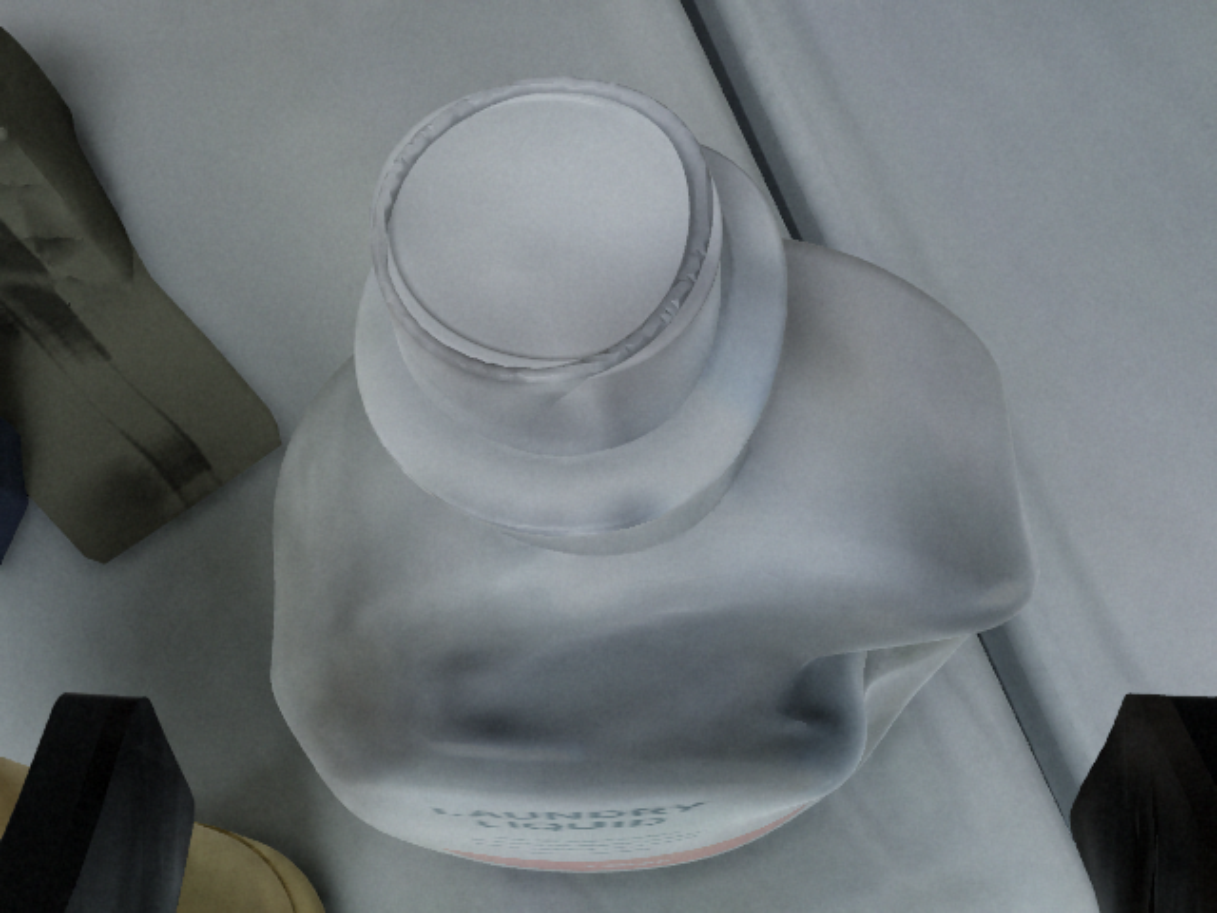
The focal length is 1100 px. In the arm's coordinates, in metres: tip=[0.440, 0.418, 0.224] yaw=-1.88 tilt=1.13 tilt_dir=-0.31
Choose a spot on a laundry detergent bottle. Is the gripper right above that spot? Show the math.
Laundry detergent bottle: at (628, 613)
Spot straight below the gripper: (616, 877)
Offset right in the picture ≈ 0.001 m
Offset up in the picture ≈ 0.023 m
Picture right, in the arm's axes = (cos(yaw), sin(yaw)) = (cos(-1.88), sin(-1.88)) = (-0.304, -0.953)
Picture up, in the arm's axes = (-sin(yaw), cos(yaw)) = (0.953, -0.304)
Move = offset right × picture right + offset up × picture up = 0.001 × (-0.304, -0.953) + 0.023 × (0.953, -0.304) = (0.022, -0.008) m
Goal = tip + move = (0.440, 0.418) + (0.022, -0.008) = (0.462, 0.410) m
Length of the move = √(0.022² + (-0.008)²) = 0.023 m
Lined up (within 0.02 m)? 0.023 ≥ 0.02, so no
